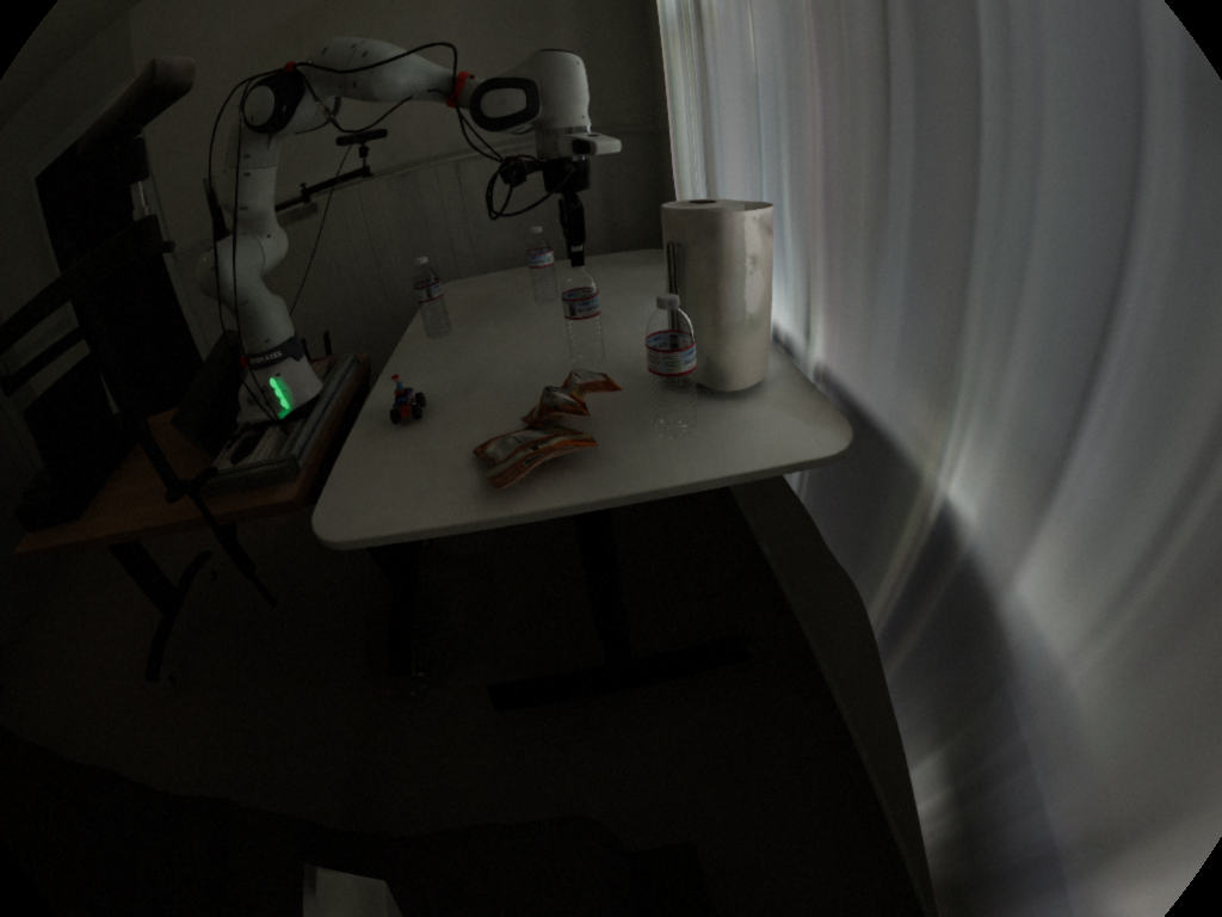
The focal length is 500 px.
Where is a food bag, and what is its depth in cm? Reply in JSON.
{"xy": [504, 460], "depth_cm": 63.7}
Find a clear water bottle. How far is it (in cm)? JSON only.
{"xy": [584, 307], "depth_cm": 79.2}
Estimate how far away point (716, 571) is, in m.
1.407
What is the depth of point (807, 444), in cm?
63.6
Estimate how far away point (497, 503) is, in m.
0.607
